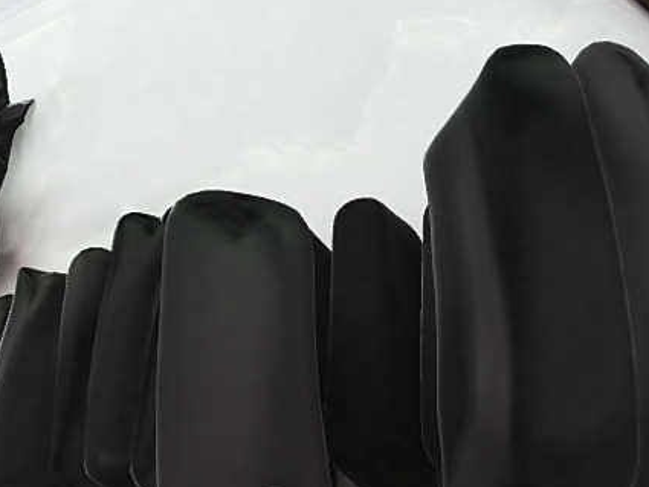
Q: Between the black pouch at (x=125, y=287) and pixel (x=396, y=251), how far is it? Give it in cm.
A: 13.4 cm
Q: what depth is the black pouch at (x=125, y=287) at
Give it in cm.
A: 22.1 cm
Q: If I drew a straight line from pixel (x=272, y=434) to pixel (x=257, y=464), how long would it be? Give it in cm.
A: 0.9 cm
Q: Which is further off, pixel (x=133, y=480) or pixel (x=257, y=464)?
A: pixel (x=133, y=480)
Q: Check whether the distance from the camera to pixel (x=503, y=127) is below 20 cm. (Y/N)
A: Y
